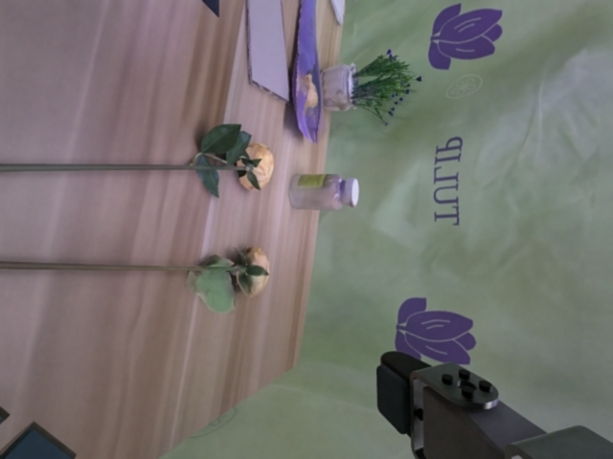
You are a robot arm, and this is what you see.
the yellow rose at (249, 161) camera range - 36.2 centimetres
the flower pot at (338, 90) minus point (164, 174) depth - 32.0 centimetres
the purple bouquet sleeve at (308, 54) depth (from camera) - 49.2 centimetres
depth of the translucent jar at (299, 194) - 50.1 centimetres
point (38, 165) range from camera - 18.4 centimetres
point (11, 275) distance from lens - 17.8 centimetres
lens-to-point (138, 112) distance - 24.6 centimetres
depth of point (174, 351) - 30.1 centimetres
